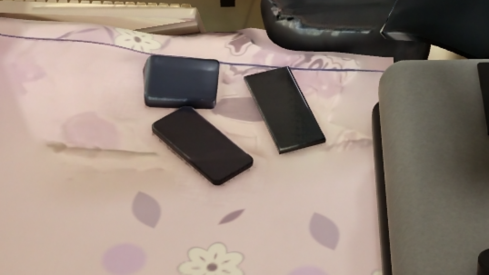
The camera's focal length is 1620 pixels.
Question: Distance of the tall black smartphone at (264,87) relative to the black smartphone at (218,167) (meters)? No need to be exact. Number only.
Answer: 0.2

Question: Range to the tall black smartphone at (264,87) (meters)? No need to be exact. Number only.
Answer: 2.5

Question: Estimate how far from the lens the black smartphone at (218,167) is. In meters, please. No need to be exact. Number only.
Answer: 2.4

